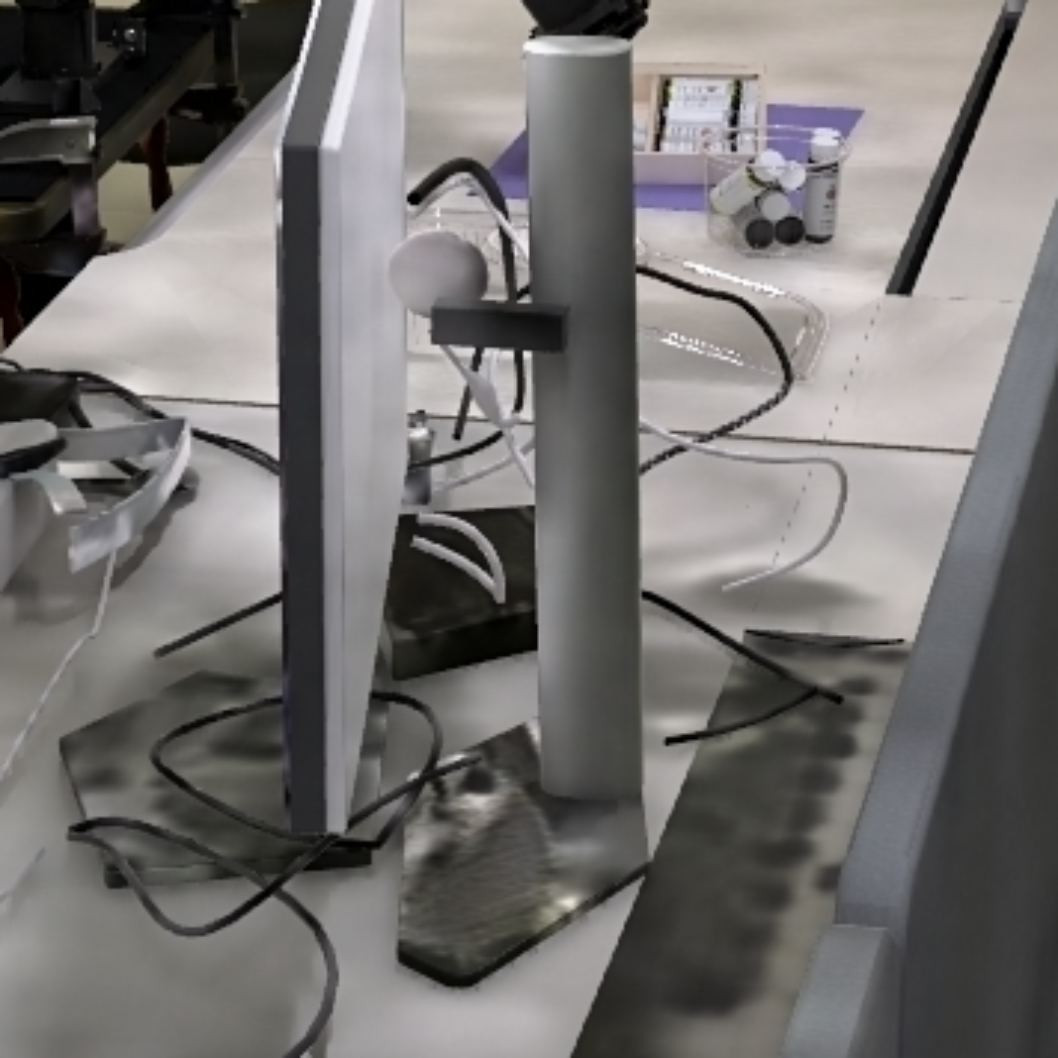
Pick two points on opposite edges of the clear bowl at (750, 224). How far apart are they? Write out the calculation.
Physical size ≈ 10.1 cm
Edge pixels: (705, 190), (841, 190)
Size in the image = 841 - 705 = 136 px
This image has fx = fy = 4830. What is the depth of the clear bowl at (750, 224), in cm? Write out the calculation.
Distance = focal length · physical size / size in the image = 4830 · 10.1 / 136 = 358.7 cm
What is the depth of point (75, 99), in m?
3.882
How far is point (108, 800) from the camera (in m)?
2.610
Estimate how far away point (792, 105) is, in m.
4.017
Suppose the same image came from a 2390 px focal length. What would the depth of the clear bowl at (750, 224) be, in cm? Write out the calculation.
Distance = focal length · physical size / size in the image = 2390 · 10.1 / 136 = 177.5 cm
